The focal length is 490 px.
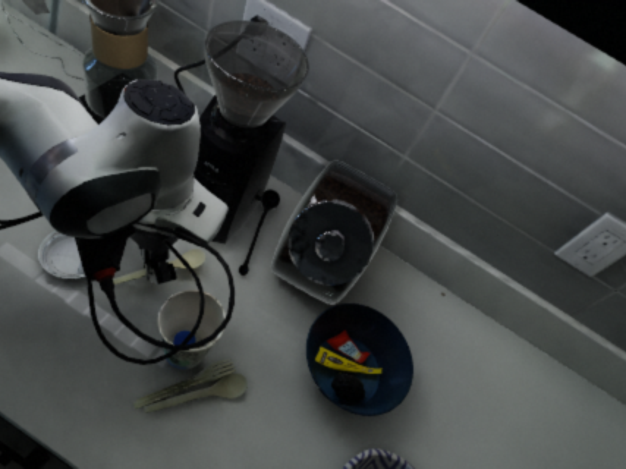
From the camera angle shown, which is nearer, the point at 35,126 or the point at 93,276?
the point at 35,126

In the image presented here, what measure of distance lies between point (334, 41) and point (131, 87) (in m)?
0.369

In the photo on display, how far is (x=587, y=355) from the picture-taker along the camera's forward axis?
34.97 inches

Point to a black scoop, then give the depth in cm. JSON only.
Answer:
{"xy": [270, 197], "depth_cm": 93.7}

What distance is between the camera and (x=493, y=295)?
90.2 centimetres

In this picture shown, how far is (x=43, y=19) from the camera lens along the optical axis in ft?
3.268

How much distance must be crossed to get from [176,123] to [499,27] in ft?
1.391

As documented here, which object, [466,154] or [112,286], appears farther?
[466,154]

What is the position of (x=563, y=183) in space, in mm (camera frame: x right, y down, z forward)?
(364, -73, 713)

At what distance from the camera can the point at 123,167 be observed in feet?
1.526

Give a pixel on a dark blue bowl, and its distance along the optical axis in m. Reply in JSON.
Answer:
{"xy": [349, 317], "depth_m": 0.799}

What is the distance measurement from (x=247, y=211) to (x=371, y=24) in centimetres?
35.7

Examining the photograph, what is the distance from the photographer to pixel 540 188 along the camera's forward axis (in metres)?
0.735

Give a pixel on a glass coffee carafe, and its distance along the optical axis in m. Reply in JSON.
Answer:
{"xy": [128, 46], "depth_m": 0.792}

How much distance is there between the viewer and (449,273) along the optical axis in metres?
0.918

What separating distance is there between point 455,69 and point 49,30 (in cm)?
83.8

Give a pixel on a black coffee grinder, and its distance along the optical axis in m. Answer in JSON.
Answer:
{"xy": [249, 126], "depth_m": 0.694}

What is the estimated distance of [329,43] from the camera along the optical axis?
0.743 m

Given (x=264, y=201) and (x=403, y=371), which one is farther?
(x=264, y=201)

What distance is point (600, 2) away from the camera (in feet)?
0.884

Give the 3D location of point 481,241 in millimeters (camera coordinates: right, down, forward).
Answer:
(293, 12, 853)
